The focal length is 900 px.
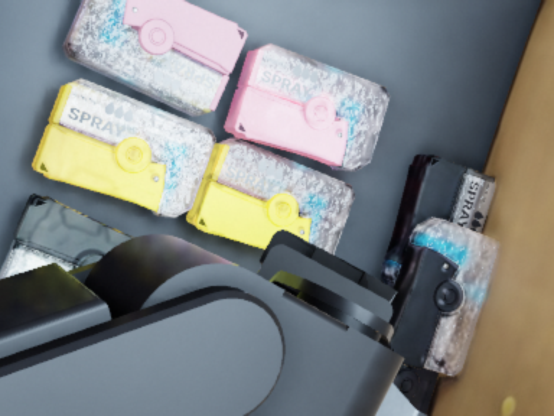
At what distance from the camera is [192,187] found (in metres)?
0.521

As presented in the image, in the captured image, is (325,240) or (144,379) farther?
(325,240)

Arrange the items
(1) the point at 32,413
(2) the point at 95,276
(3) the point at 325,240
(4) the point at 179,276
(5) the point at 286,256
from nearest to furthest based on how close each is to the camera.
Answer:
(1) the point at 32,413 < (4) the point at 179,276 < (2) the point at 95,276 < (5) the point at 286,256 < (3) the point at 325,240

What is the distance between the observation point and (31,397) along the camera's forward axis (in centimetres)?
25.1

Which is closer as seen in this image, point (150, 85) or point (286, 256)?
point (286, 256)

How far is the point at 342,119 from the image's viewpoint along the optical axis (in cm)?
55.0

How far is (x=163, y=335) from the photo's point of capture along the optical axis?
0.874 feet

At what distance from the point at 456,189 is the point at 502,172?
3.4cm

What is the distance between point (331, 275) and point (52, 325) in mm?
186

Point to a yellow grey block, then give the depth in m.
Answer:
(130,165), 0.504 m

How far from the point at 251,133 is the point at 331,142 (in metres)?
0.051

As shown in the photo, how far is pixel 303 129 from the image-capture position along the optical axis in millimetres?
540

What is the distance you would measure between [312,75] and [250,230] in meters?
0.100

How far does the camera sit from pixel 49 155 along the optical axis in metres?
0.491

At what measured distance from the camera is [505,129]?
601 mm

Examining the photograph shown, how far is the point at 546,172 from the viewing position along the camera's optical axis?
0.543 metres

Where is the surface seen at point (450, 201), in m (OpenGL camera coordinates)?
(0.111, 0.004, -0.579)

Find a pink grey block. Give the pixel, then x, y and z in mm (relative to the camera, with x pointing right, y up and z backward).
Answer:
(261, 110), at (-9, 57, -530)

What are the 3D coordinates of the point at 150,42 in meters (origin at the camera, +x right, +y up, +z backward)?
(-0.070, 0.092, -0.502)
